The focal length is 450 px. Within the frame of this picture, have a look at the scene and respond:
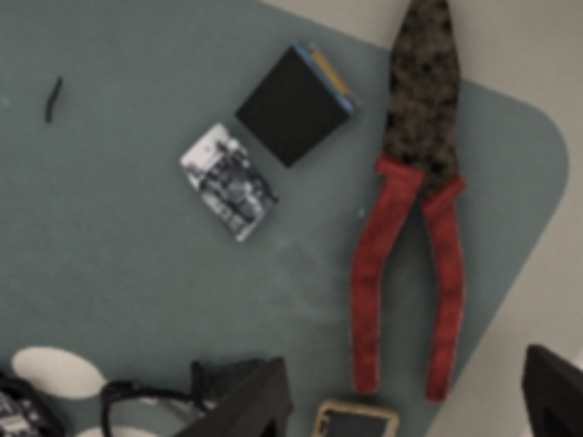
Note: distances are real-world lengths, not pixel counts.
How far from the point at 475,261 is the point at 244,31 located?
4.98 inches

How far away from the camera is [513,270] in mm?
181

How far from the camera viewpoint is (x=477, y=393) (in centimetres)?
21.0

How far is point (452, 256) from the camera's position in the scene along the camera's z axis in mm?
169

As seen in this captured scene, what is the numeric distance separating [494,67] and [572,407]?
0.400 ft

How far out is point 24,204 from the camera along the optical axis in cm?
20.9

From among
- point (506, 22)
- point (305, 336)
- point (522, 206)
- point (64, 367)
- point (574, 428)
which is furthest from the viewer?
point (64, 367)

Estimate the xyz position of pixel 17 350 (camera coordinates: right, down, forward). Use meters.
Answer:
(-0.129, 0.066, 0.244)

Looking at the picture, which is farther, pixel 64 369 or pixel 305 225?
pixel 64 369

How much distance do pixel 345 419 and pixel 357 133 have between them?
14.3 centimetres

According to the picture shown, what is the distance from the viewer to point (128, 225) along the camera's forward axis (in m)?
0.205

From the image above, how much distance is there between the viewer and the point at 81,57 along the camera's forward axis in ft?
0.592

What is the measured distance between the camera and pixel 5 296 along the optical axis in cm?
23.1

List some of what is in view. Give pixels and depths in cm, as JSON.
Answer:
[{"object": "red handled pliers", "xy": [430, 29], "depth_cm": 14.4}, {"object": "black display panel", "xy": [272, 109], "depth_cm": 17.1}, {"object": "gold watch case", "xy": [352, 435], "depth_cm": 22.3}]

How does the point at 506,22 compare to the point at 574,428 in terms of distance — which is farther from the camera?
the point at 506,22

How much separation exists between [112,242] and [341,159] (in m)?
0.106

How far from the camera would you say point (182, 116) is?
0.597 ft

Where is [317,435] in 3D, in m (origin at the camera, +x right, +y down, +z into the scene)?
(0.015, 0.113, 0.226)
